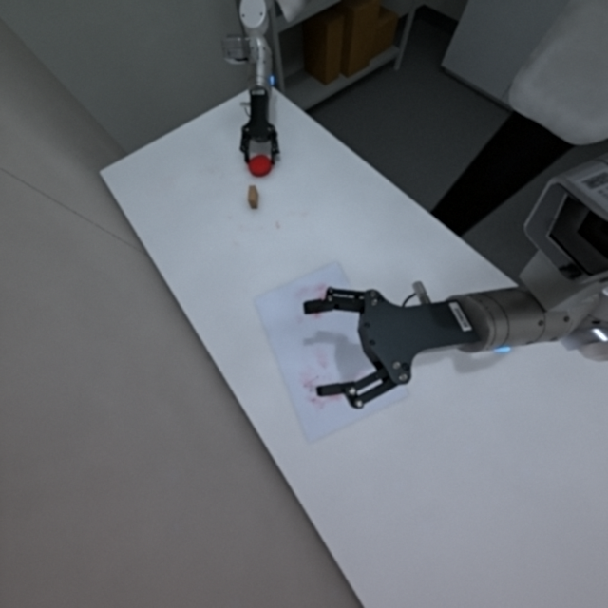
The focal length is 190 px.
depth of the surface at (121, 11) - 99.2 centimeters
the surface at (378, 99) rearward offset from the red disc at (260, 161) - 111.0 centimeters
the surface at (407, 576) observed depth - 28.6 centimeters
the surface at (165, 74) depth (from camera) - 123.4 centimeters
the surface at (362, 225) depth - 45.1 centimeters
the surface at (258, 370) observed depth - 37.8 centimeters
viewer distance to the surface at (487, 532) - 29.3 centimeters
